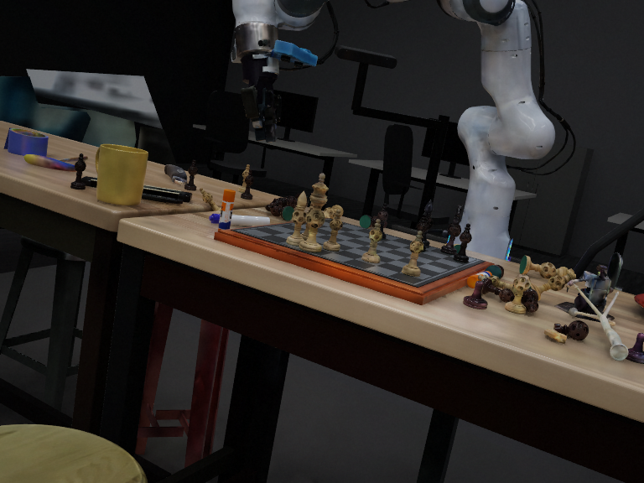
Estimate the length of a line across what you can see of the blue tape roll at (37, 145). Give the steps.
Actual span: about 10.9 cm
Opposite edges: (5, 139), (47, 146)
Span in pixels = sqrt((47 - 5)^2 + (146 - 139)^2) = 43 px
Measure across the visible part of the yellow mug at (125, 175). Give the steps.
Actual span: about 8.7 cm
Opposite edges: (96, 171), (145, 178)
Span in pixels = sqrt((145 - 96)^2 + (178 - 171)^2) = 49 px
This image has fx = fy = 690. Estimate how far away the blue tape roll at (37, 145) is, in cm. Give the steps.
Distance = focal length * actual span / span in pixels = 690 * 10.9 / 43 = 174.9 cm
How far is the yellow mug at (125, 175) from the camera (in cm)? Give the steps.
Distance = focal length * actual span / span in pixels = 690 * 8.7 / 49 = 122.5 cm
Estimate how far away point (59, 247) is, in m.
1.33
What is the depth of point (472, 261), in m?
1.27
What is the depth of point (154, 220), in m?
1.21
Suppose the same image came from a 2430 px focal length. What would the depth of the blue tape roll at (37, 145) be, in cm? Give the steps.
Distance = focal length * actual span / span in pixels = 2430 * 10.9 / 43 = 616.0 cm
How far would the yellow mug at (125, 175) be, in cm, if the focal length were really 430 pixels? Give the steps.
Distance = focal length * actual span / span in pixels = 430 * 8.7 / 49 = 76.3 cm
